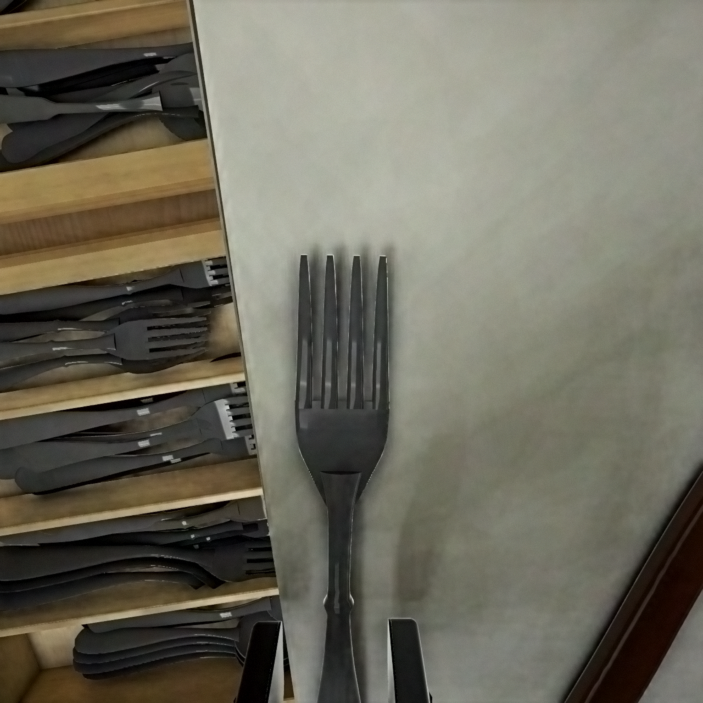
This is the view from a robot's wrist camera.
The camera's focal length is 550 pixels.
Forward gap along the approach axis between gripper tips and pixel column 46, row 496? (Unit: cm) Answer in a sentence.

Along where the gripper points, the separation between its tips and pixel column 46, row 496 is 20.0 cm.

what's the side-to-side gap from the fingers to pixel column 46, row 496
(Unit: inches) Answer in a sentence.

Measured left/right from the fingertips, pixel column 46, row 496 sits 7.4 in left.

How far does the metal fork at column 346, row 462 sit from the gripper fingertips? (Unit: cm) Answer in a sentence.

From the fingertips, the distance to the metal fork at column 346, row 462 comes to 4.6 cm.

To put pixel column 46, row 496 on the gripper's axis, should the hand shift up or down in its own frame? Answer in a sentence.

In the gripper's frame, pointing straight at pixel column 46, row 496 requires the gripper to move down.

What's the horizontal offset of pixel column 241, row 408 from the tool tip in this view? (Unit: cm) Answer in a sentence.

The sideways correction needed to align the end effector with pixel column 241, row 408 is 6.2 cm left.

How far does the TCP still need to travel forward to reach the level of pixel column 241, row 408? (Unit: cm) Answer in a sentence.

The fingertips would come level with pixel column 241, row 408 after a forward move of 19.7 cm.

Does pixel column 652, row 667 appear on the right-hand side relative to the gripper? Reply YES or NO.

YES

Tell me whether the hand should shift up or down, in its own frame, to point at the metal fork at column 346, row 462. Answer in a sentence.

In the gripper's own frame, pointing straight at the metal fork at column 346, row 462 requires the gripper to move up.

